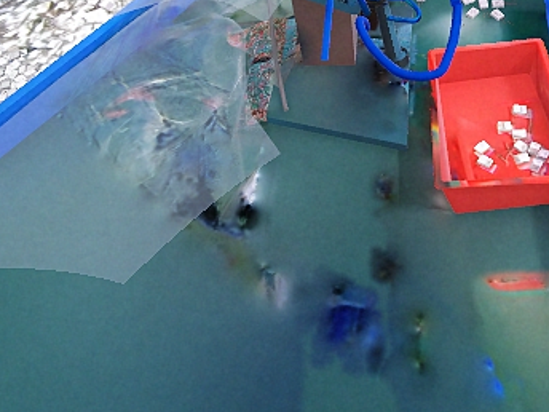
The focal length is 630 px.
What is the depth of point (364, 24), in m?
0.58
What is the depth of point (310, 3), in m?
0.71
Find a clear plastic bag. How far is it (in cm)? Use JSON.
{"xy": [177, 128], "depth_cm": 69.7}
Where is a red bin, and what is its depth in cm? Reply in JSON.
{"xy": [484, 96], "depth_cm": 76.6}
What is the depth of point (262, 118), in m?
0.78
